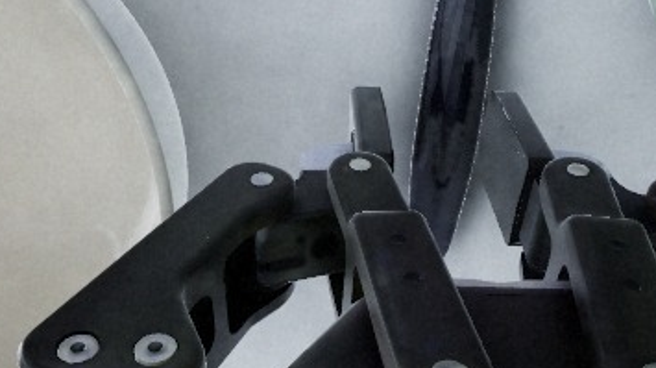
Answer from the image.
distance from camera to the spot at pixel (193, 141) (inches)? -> 9 inches.
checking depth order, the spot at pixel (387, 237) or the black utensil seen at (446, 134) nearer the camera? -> The spot at pixel (387, 237).
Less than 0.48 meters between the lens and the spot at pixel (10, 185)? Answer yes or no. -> Yes.
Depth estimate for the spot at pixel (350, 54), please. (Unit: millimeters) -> 201 millimeters.
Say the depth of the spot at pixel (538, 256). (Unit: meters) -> 0.13 meters.
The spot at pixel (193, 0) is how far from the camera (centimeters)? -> 20 centimeters.
